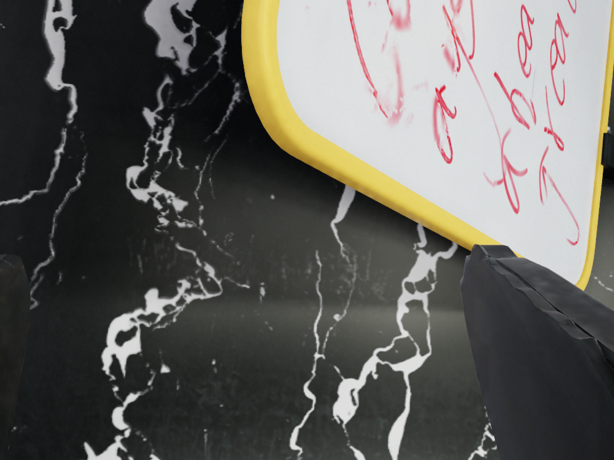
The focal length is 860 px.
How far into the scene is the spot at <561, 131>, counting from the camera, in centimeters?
35.6
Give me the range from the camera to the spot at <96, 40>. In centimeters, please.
39.5
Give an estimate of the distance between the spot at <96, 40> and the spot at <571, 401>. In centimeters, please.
33.6
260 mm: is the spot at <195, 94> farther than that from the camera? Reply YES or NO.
YES
